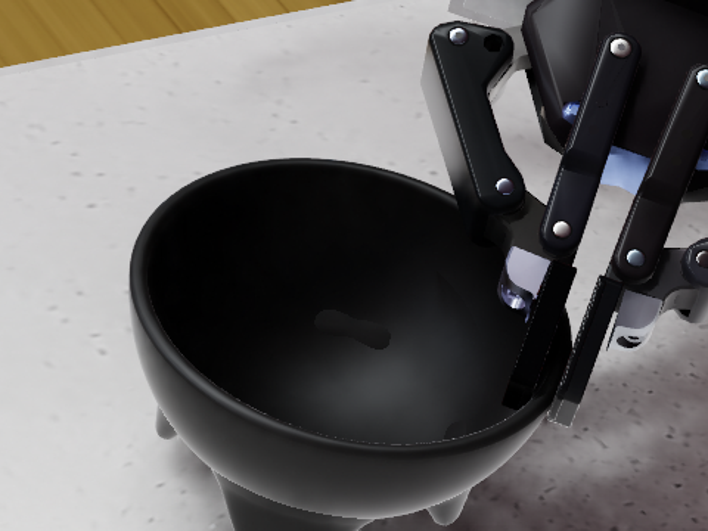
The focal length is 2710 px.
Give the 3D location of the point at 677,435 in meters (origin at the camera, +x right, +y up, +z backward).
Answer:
(0.100, -0.053, -0.837)

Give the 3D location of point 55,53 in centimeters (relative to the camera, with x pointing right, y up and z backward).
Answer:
(-25.9, 18.3, -235.7)

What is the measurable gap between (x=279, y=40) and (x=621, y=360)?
0.588ft

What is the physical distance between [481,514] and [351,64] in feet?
0.701

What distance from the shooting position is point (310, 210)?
2.575 ft

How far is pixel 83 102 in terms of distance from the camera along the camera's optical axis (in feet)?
2.945

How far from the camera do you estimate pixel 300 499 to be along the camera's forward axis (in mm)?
711

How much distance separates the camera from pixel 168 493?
0.771 m

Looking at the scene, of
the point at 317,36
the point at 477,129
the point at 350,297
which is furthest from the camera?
the point at 317,36

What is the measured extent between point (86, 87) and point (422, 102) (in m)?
0.118

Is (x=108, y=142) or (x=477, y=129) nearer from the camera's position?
(x=477, y=129)

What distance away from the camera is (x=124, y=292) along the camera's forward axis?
2.728ft

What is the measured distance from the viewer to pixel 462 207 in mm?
756

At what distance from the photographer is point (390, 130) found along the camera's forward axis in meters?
0.923

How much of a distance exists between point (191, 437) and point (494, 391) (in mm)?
97

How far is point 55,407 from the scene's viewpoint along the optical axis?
2.583 ft

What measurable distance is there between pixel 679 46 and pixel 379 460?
15.5 cm

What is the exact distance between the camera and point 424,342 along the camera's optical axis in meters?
0.788

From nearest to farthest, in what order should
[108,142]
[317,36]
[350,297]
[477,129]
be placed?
[477,129] → [350,297] → [108,142] → [317,36]

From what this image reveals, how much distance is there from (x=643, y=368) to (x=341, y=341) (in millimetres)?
117

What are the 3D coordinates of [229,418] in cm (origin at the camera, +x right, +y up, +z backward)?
(-3.2, -3.9, -69.5)

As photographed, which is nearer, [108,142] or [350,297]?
[350,297]

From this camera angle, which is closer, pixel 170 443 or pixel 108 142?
pixel 170 443
